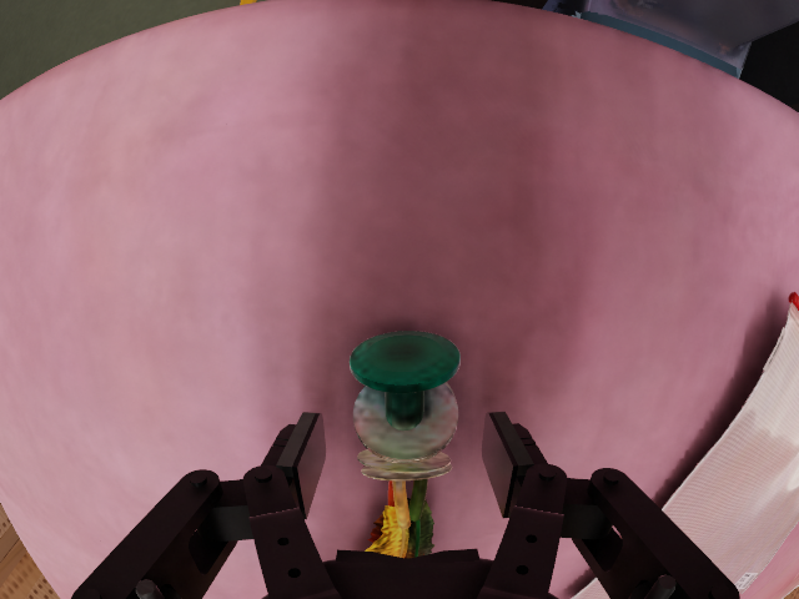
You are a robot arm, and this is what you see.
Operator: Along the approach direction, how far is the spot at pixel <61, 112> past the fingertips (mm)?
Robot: 21 mm
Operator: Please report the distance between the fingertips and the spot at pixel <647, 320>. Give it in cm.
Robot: 12 cm
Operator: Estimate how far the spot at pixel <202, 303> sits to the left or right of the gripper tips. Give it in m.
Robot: Left 0.09 m
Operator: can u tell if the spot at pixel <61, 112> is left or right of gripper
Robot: Left
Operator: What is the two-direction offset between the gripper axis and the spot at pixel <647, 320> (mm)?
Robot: Right 113 mm / up 39 mm
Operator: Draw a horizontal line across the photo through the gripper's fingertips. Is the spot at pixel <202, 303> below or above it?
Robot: Above
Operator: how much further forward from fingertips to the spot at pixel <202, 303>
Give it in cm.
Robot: 2 cm
